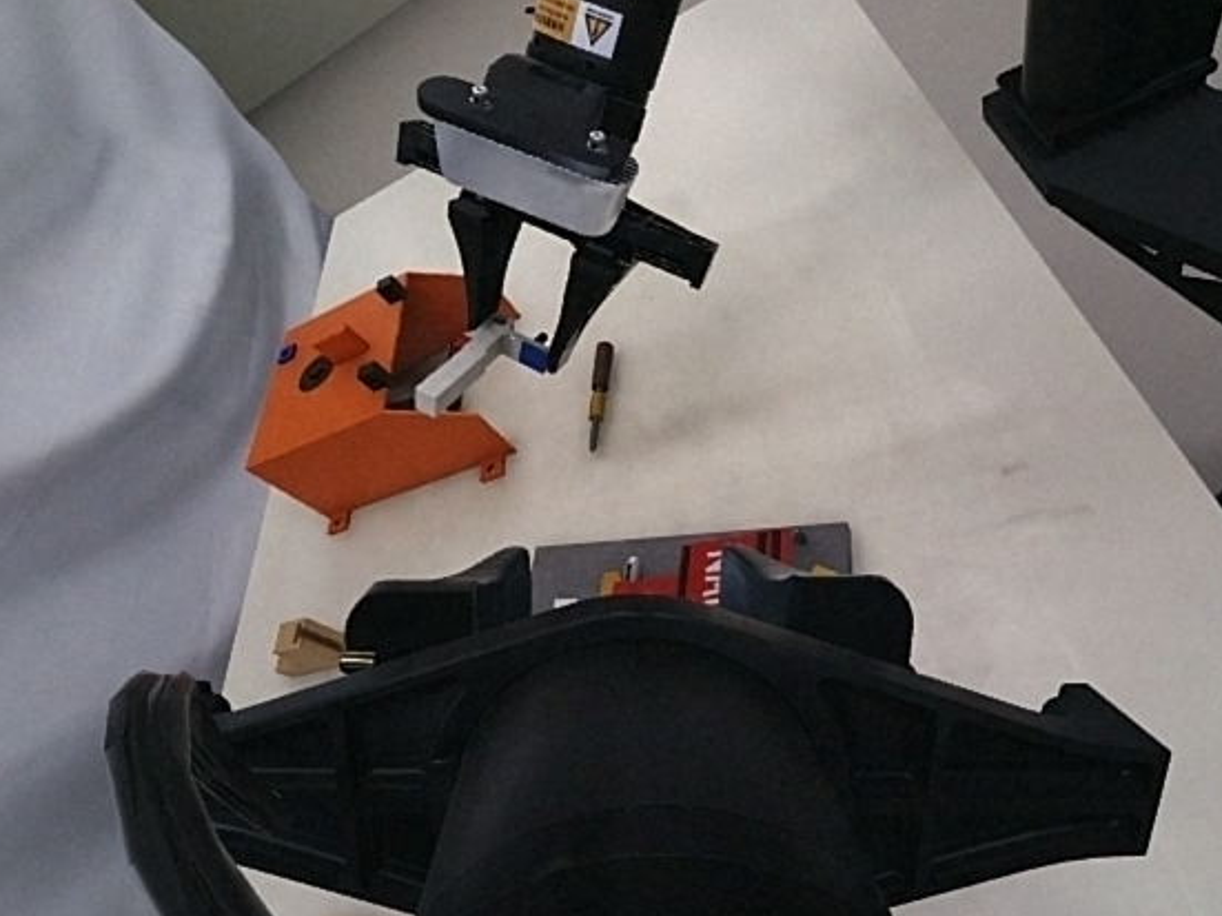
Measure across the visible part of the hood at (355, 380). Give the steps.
Real size ~ 18.8 cm
Endpoints: (331, 308), (395, 494)
Apparent size = sqrt((395 - 331)**2 + (494 - 308)**2) = 197 px
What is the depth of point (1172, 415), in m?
1.048
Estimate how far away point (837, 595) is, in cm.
12.4
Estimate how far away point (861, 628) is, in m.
0.125
